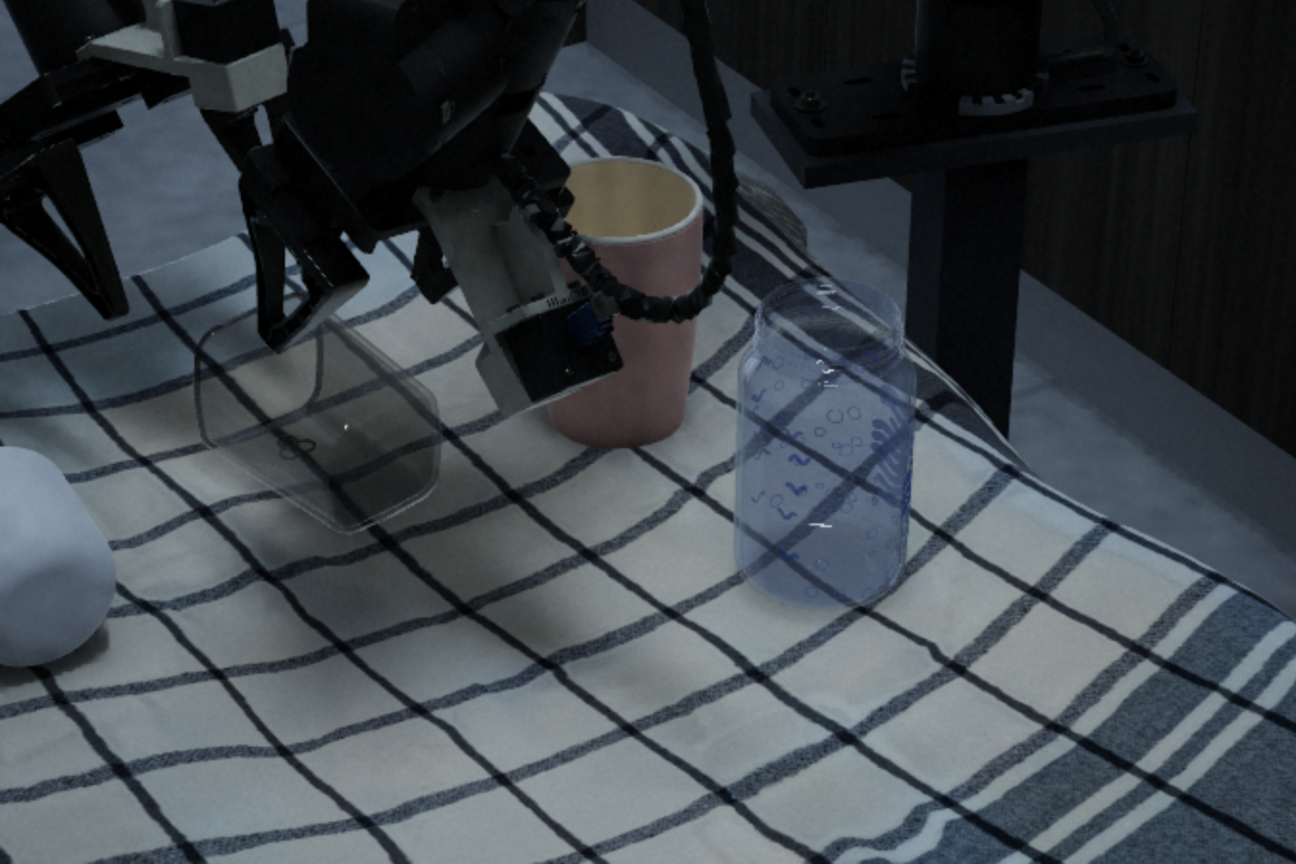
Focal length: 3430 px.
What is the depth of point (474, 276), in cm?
127.5
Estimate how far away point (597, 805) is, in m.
1.265
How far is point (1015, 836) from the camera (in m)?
1.255
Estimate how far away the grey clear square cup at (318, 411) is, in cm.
142.9
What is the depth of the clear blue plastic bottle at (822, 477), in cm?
136.6
